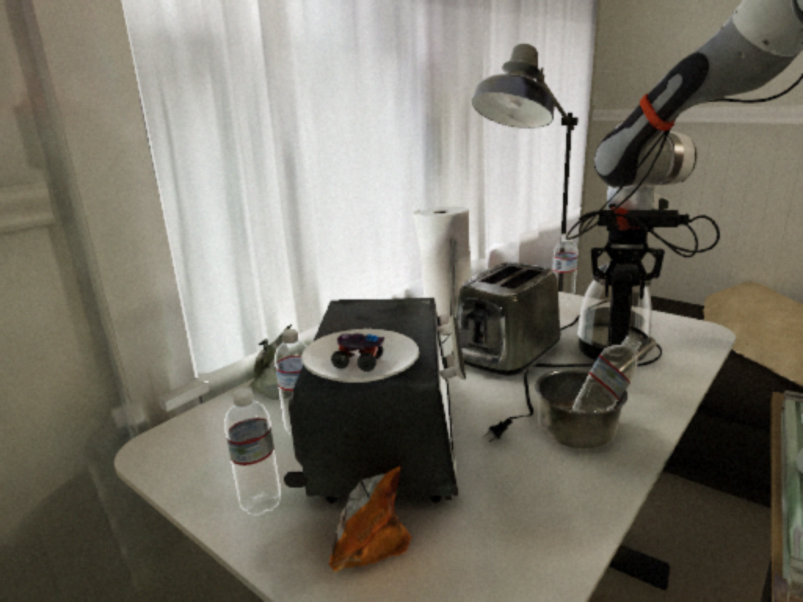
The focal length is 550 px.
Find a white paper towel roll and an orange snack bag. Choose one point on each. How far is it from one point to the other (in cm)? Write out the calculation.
White paper towel roll: pixel (450, 226), depth ≈ 136.3 cm
Orange snack bag: pixel (367, 508), depth ≈ 73.2 cm
Difference across the image ≈ 48.8 cm
Depth difference = 136.3 - 73.2 = 63.1 cm
Straight-line distance = √(difference across the image² + depth difference²) = √(48.8² + 63.1²) = 79.8 cm
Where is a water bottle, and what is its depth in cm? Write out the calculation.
Location: (259, 475)
Opposite edges: (230, 462), (274, 455)
Size in the image = √((274 - 230)² + (462 - 455)²) = 45 px
Real size ≈ 6.1 cm
Depth = focal length · real size / size in the image = 550 · 6.1 / 45 = 74.6 cm
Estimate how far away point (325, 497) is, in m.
0.84
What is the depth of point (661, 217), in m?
1.02
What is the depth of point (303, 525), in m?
0.80
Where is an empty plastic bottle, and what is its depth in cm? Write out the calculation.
Location: (614, 380)
Opposite edges: (591, 368), (627, 387)
Size in the image = √((627 - 591)² + (387 - 368)²) = 41 px
Real size ≈ 7.2 cm
Depth = focal length · real size / size in the image = 550 · 7.2 / 41 = 96.6 cm
